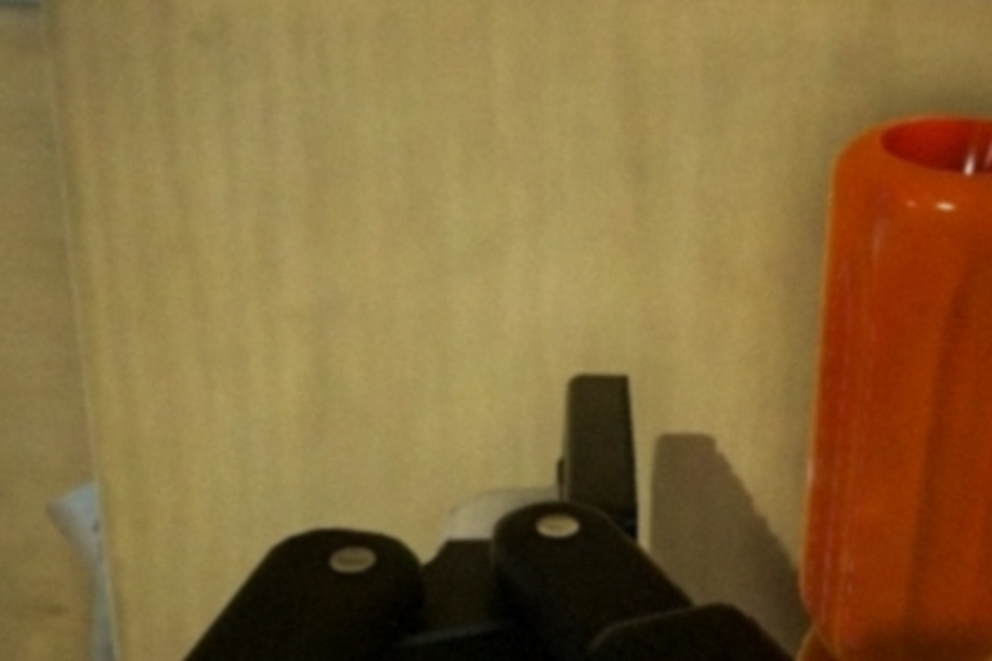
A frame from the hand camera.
* **finger-to-spot at pixel (x=53, y=12) gap:** 11.8 cm
* **planar TCP move to the spot at pixel (x=223, y=548):** 9.0 cm to the left; 3.1 cm down
* **jaw tip to the spot at pixel (x=225, y=312) distance:** 8.9 cm
* **the spot at pixel (x=223, y=548) ahead of fingertips along the gripper's axis:** 2.0 cm
